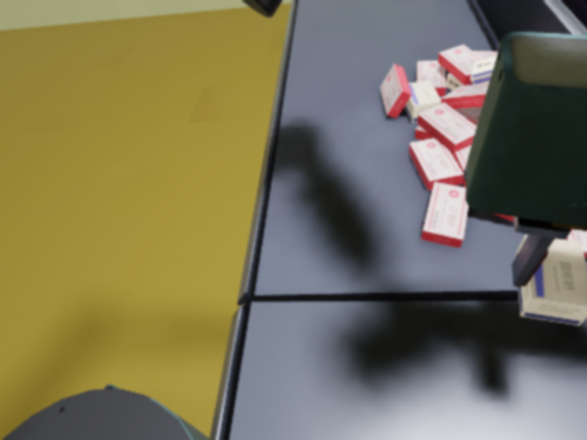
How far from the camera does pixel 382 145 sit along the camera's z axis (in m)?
0.488

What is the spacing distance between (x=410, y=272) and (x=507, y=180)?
0.656 ft

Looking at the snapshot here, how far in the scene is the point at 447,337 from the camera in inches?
12.64

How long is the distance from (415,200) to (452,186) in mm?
41

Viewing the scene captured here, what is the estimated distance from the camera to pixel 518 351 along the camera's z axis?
0.999ft

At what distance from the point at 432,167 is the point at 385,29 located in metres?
0.375

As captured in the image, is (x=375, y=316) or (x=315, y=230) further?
(x=315, y=230)

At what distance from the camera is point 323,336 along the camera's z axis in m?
0.340

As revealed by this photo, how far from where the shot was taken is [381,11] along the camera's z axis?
2.395 ft

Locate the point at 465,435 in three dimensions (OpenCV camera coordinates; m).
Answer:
(0.123, 0.154, 0.275)

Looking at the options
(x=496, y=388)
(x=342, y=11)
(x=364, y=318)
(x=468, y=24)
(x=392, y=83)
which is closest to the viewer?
(x=496, y=388)

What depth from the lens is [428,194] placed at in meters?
0.424

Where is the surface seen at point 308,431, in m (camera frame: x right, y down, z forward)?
(0.012, 0.158, 0.294)

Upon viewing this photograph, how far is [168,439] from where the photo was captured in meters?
0.751

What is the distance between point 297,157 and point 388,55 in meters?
0.269

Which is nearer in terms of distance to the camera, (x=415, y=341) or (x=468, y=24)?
(x=415, y=341)

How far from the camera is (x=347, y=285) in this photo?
14.50 inches
